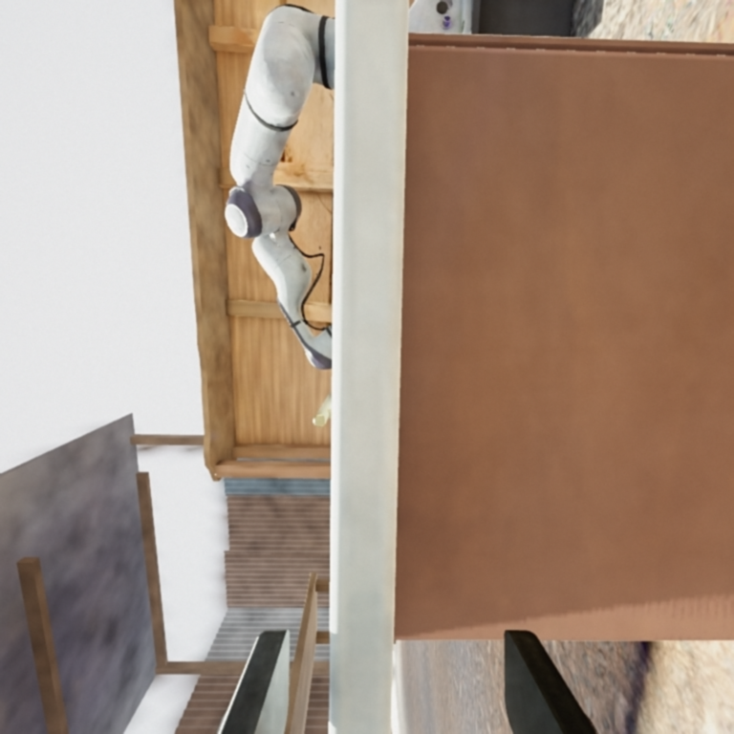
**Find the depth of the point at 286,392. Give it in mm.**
Roughly 1323 mm.

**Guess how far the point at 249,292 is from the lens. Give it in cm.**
It's about 125.7 cm away.

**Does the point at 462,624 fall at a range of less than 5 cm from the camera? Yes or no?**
no

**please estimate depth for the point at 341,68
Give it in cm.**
Roughly 6.9 cm from the viewpoint.

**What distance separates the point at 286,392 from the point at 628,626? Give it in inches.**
That's roughly 49.7 in.

